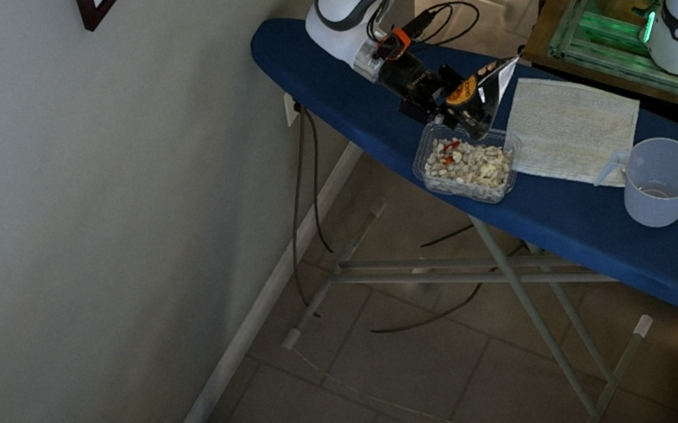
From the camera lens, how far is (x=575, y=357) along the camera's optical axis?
11.732 ft

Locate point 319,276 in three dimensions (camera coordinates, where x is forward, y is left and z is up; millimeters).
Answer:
(3739, 50, -163)

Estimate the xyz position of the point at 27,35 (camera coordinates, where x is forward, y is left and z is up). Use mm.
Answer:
(2200, 463, 261)

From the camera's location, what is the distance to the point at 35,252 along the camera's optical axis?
246.6 centimetres

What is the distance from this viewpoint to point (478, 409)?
351.8cm

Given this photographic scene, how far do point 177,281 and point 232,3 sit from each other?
61.3 cm

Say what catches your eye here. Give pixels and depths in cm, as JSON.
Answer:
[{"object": "black packet", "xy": [488, 82], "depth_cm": 253.5}, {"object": "translucent measuring jug", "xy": [667, 164], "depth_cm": 271.5}]

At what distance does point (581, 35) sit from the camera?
303.3cm

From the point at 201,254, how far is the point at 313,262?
0.641 metres

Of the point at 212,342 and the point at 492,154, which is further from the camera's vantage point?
the point at 212,342

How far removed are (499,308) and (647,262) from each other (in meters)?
1.019

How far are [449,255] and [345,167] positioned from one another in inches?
14.07

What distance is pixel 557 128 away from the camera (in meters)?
2.833

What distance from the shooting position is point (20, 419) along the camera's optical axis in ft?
8.662

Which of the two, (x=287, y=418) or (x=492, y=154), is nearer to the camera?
(x=492, y=154)

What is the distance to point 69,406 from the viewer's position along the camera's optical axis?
2816 millimetres

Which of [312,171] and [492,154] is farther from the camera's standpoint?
[312,171]

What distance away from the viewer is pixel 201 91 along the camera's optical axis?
285.9cm
